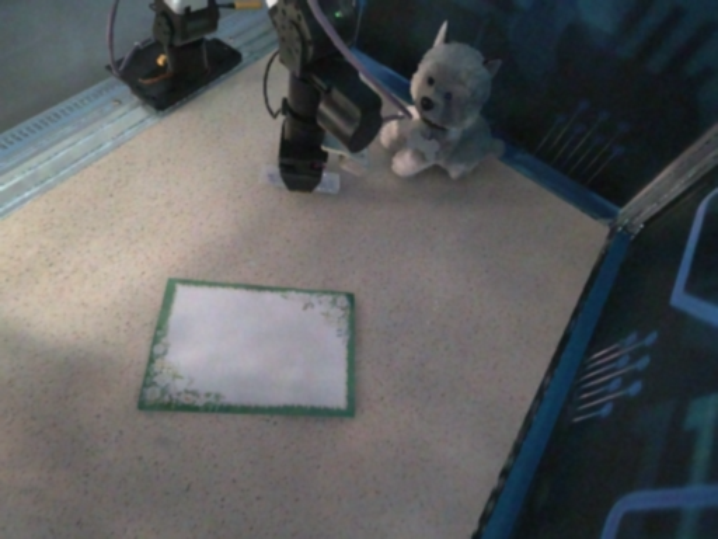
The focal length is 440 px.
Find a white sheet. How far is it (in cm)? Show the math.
Position in the image: (208, 345)
Edges: (151, 344), (354, 352)
Span in pixels = sqrt((354 - 151)**2 + (352 - 344)**2) = 203 px
Physical span ~ 25.0 cm
Distance = focal length * physical span / span in pixels = 440 * 25.0 / 203 = 54.2 cm
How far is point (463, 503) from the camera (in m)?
0.51
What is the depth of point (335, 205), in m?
0.69
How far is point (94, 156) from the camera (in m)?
0.66
